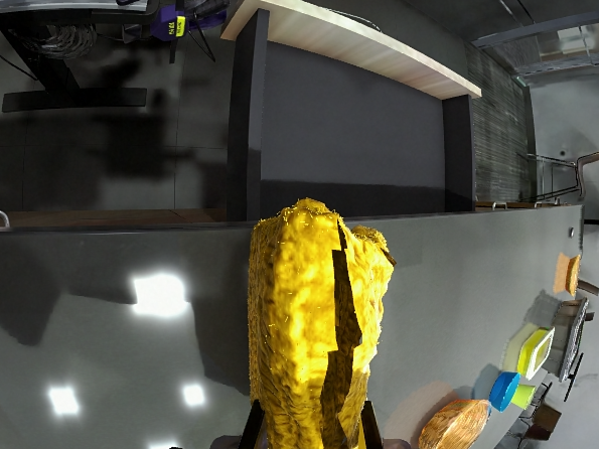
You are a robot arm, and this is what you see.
* **the wicker basket at (436, 435) L/R of the jaws:** right
* **pixel (227, 0) L/R of the jaws:** left
* **pixel (442, 431) L/R of the jaws:** right
* **pixel (251, 340) L/R of the jaws:** left
* **the wicker basket at (436, 435) distance to camera:** 36 centimetres
* **camera depth of pixel (442, 431):** 36 centimetres
